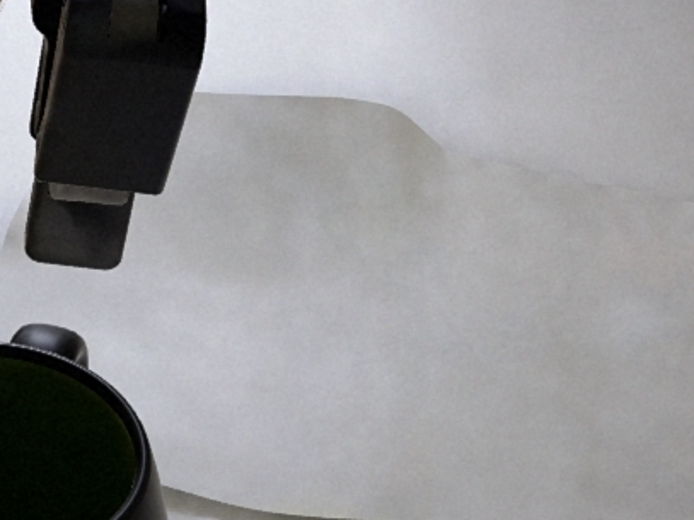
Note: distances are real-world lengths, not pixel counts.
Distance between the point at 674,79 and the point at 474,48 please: Close to 0.075 meters.
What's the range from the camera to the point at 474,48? Maybe 1.121 meters.
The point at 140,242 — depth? The point at 140,242 sits about 1.015 meters away.
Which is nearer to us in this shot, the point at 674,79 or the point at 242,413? The closer one is the point at 242,413.
